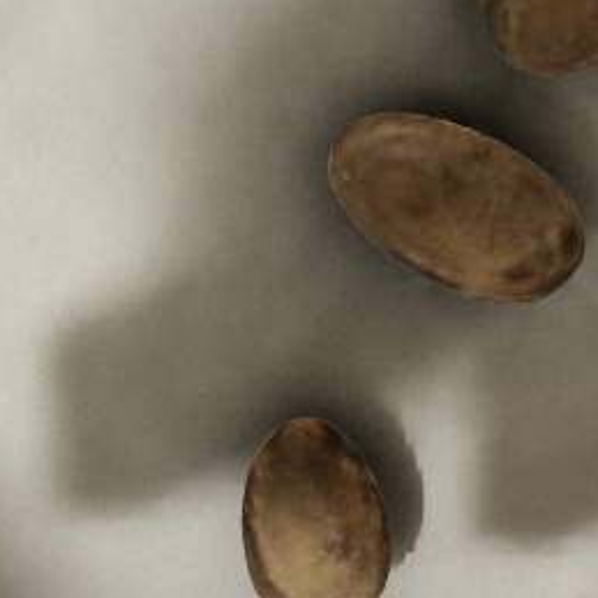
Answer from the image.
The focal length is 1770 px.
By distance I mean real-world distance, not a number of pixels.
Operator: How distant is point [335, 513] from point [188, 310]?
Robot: 0.021 metres
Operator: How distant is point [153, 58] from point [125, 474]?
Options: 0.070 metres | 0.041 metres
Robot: 0.041 metres
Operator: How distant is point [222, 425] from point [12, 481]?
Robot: 0.020 metres
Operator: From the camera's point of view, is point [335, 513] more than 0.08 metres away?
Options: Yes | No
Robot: Yes
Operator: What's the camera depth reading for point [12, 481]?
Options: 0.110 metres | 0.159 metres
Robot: 0.159 metres
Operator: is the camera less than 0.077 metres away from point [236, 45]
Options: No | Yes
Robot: No
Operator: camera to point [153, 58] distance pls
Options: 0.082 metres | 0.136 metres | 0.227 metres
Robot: 0.136 metres
